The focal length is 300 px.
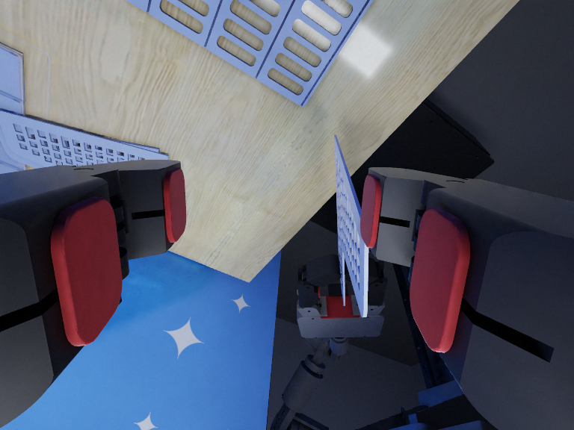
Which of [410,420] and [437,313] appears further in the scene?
[410,420]

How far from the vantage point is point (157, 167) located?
0.131 metres

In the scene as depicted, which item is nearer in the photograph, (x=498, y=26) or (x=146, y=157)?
(x=146, y=157)

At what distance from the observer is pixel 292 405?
0.797 m

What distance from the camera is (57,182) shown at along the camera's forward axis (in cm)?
7.8

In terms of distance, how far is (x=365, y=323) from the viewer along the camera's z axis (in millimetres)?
621

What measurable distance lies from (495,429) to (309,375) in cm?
57.1

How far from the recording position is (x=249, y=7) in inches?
15.33

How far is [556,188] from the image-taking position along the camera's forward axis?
1.441 meters

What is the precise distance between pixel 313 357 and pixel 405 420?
35.3 cm

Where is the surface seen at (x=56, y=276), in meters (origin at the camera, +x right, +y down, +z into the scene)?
(-0.048, 0.013, 0.063)

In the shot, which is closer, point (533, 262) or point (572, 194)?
point (533, 262)

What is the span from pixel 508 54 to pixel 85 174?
1413 millimetres

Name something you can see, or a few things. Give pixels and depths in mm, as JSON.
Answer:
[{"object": "slotted rectangular panel", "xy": [220, 16], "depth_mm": 398}]

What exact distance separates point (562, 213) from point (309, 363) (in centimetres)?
85.1

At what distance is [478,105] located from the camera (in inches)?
47.08

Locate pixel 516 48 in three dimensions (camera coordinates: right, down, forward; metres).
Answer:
(0.808, -0.587, 1.058)

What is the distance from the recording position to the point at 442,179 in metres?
0.113
